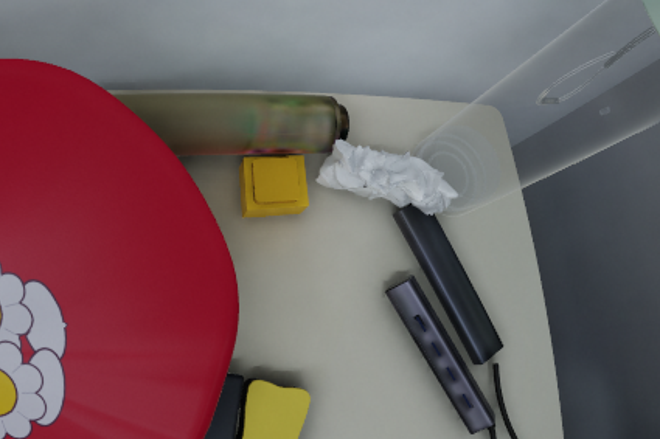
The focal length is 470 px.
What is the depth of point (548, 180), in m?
0.500
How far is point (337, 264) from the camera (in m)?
0.298
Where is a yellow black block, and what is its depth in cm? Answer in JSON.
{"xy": [269, 416], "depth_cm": 23.6}
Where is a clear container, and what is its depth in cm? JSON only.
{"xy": [611, 86], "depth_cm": 18.1}
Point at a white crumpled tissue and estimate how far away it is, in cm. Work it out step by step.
Pixel: (359, 177)
Endpoints: (326, 158), (457, 194)
Size in pixels = √((457 - 326)² + (194 - 158)²) = 136 px
True size ≈ 8.7 cm
Distance = focal length × true size / size in pixels = 470 × 8.7 / 136 = 30.1 cm
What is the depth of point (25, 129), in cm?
14.5
